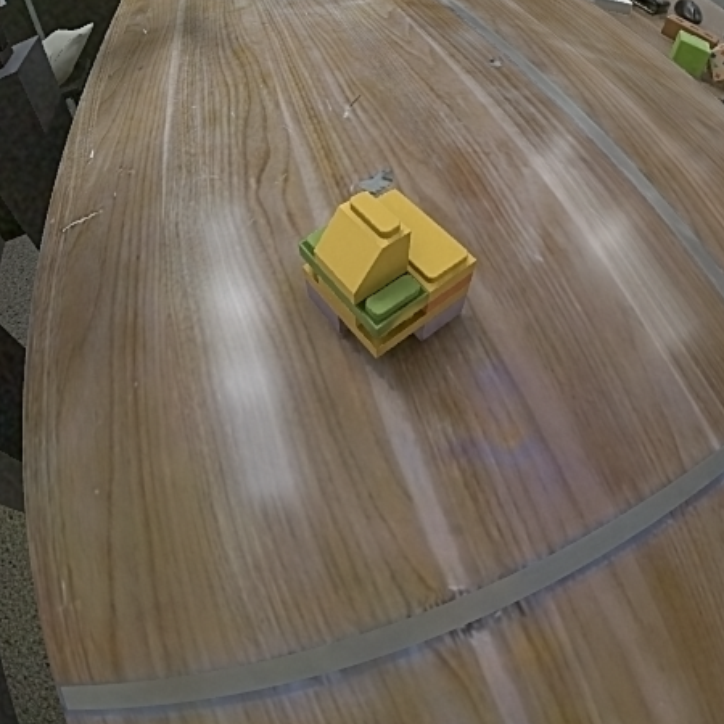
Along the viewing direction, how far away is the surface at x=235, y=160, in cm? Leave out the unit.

33.2

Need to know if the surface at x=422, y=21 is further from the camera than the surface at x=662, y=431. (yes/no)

yes

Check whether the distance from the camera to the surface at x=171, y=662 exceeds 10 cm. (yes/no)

yes

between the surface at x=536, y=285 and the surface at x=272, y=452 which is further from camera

surface at x=536, y=285

